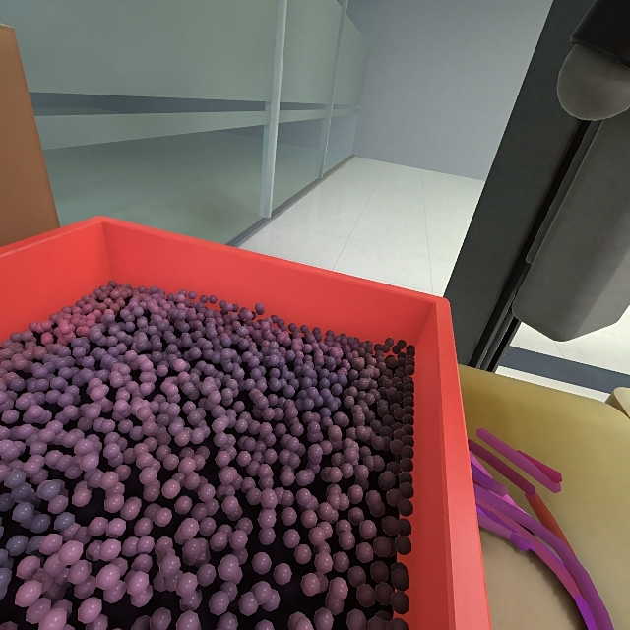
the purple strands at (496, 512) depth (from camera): 16.0 cm.
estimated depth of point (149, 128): 128.6 cm.
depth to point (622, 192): 40.4 cm.
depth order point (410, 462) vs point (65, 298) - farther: Point (65, 298).
